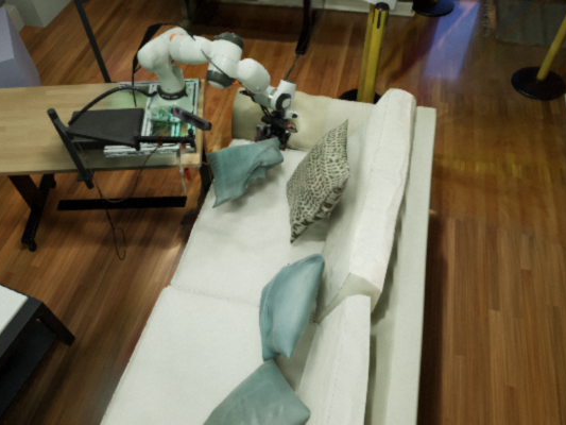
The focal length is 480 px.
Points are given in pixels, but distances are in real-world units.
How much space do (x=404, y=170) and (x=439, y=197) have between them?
1.087 meters

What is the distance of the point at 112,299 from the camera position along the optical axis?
8.427ft

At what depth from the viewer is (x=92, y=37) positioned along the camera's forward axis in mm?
2324

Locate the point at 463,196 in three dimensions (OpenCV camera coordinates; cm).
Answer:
(109.3, -10.0, 295.5)

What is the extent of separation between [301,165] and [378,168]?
375mm

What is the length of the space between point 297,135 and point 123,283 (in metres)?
1.252

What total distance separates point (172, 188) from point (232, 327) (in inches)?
53.08

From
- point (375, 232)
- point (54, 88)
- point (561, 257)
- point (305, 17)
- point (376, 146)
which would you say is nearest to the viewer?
point (375, 232)

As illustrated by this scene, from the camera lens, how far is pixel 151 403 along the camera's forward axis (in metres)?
1.754

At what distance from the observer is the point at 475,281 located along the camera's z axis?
8.542 feet

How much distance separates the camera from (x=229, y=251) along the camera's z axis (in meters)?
2.155

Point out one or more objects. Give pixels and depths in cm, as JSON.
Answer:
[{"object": "blue pillow", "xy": [230, 173], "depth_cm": 219.0}, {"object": "belt post", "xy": [376, 53], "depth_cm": 255.3}, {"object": "patterned leaf pillow", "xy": [324, 171], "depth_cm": 196.5}]

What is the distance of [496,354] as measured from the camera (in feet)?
7.747

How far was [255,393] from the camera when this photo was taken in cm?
162.2

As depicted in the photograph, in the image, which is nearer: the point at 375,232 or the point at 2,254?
the point at 375,232

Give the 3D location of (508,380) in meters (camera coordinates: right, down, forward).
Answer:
(1.050, 0.786, 2.284)

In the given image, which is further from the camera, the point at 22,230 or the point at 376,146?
the point at 22,230

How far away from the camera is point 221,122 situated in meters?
3.397
